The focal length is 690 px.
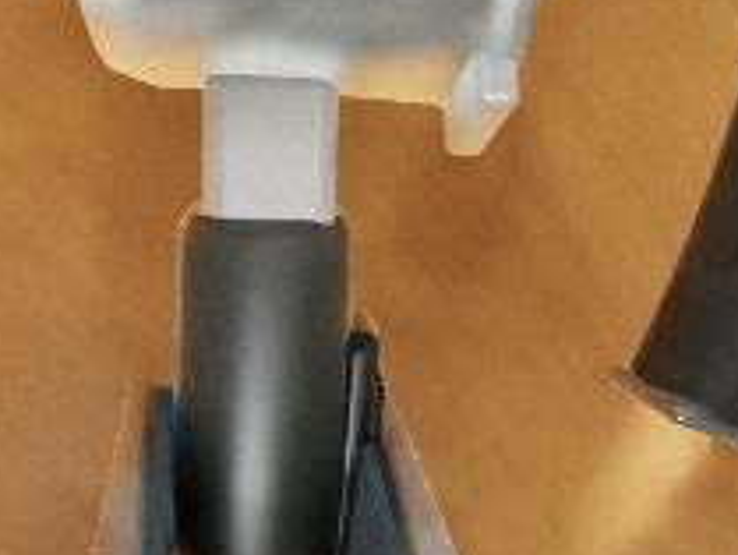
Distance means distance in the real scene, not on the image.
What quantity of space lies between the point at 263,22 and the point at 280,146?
0.017m

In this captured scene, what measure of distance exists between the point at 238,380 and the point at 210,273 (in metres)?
0.014

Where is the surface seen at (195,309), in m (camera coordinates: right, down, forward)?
(-0.022, 0.004, 0.087)

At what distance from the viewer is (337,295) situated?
9.0 centimetres

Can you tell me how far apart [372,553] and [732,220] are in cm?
6.9

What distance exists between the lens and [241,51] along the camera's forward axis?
0.076 metres

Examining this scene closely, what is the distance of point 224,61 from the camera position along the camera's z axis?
0.078 metres

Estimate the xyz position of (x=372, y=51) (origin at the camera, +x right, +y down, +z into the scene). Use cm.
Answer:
(0.1, -2.5, 7.6)

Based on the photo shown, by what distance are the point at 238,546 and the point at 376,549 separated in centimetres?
2.1

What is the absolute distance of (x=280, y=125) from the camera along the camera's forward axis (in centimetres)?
8.3

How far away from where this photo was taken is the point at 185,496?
0.094m

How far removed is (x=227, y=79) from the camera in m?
0.081

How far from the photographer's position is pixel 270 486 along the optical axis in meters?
0.091

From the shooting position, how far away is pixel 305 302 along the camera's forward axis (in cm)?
8.6

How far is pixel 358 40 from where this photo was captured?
7.5cm

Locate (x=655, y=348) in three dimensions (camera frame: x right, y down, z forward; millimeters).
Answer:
(43, 10, 98)
